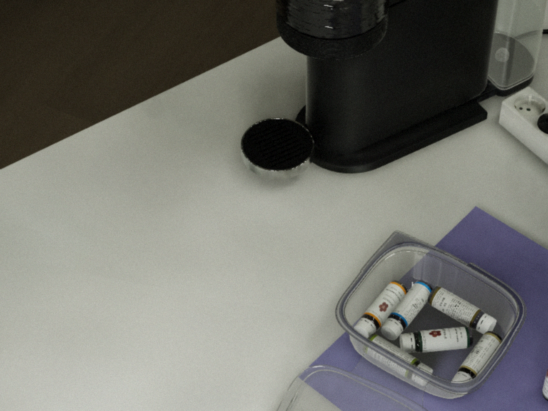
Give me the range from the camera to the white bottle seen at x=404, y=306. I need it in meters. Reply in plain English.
The estimated depth of the white bottle seen at x=404, y=306 from the camera is 1.51 meters.
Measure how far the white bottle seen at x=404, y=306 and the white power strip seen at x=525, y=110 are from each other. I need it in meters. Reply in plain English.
The white bottle seen at x=404, y=306 and the white power strip seen at x=525, y=110 are 0.35 meters apart.
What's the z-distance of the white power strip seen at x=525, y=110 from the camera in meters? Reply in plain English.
In this image, the depth of the white power strip seen at x=525, y=110 is roughly 1.72 meters.
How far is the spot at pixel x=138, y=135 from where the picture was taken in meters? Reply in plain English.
The spot at pixel x=138, y=135 appears at a camera distance of 1.73 meters.
